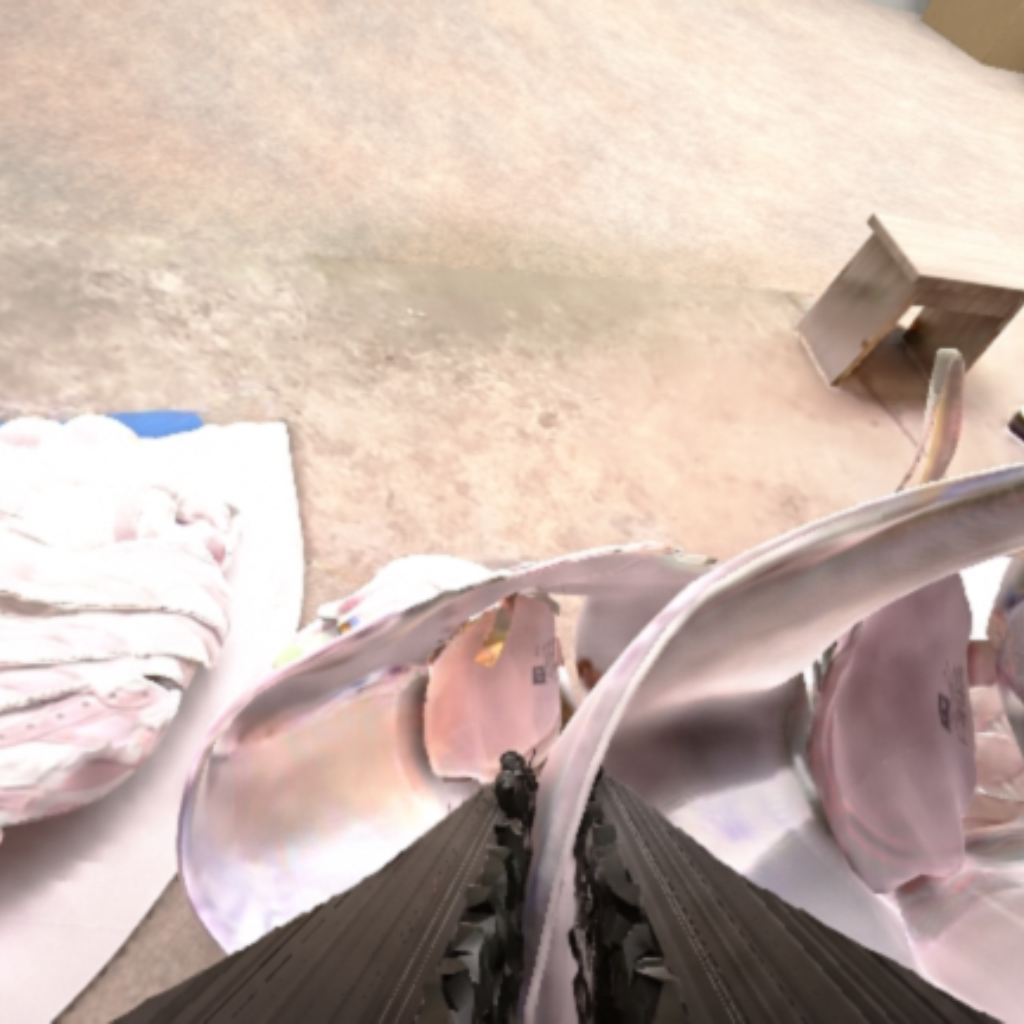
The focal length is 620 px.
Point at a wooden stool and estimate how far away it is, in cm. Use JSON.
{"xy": [963, 306], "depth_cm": 104.7}
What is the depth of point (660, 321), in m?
1.16
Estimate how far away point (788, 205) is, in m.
1.63
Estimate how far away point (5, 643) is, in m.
0.44
